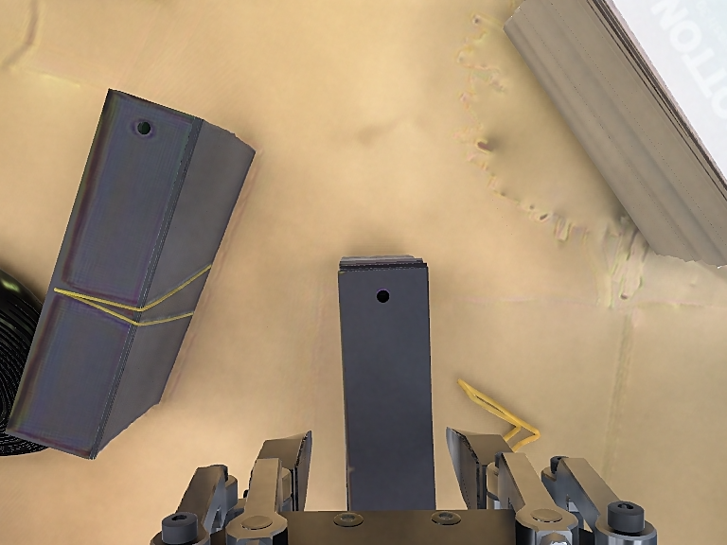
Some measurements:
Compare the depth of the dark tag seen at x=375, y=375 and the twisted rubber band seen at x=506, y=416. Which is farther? The twisted rubber band
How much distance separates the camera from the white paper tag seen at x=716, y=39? 19.3 centimetres
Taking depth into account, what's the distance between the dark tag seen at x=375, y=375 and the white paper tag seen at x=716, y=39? 15.0 centimetres
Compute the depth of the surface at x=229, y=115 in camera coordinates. 30.2 centimetres
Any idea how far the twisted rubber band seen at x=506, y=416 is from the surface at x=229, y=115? 19.1 centimetres
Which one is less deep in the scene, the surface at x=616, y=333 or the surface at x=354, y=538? The surface at x=354, y=538
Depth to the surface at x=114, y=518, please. 31.2 centimetres
